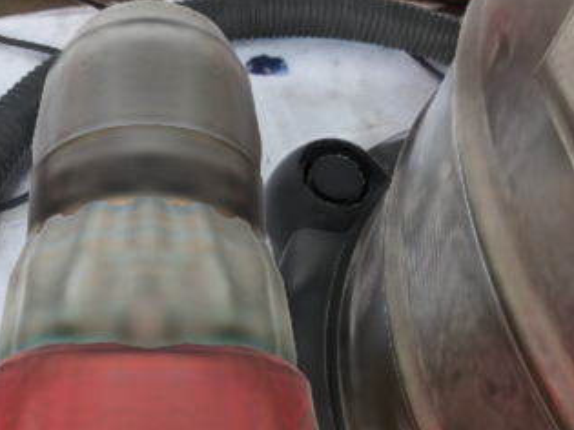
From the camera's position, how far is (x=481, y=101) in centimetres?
18.2

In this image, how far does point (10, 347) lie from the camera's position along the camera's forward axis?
0.090 m

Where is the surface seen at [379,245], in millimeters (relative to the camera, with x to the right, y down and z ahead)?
(39, 12, 280)

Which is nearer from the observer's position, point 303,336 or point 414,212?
point 414,212

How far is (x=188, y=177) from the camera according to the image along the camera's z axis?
101mm

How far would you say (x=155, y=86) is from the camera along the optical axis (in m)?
0.107

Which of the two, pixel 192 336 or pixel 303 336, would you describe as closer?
pixel 192 336

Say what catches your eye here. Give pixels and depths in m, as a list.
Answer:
- red cordless drill (150,390): 0.077 m

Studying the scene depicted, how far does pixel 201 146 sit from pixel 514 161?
0.089 metres

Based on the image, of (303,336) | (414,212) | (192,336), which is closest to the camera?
(192,336)

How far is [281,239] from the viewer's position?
0.378 m

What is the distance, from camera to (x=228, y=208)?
0.104m

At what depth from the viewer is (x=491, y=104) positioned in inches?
6.89

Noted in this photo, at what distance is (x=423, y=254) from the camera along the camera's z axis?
21.8cm

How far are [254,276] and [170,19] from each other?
0.169 ft

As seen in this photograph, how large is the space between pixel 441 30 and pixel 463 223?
370 millimetres

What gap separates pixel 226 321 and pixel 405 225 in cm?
16.2

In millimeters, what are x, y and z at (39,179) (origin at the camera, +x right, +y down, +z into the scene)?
(-41, -6, 106)
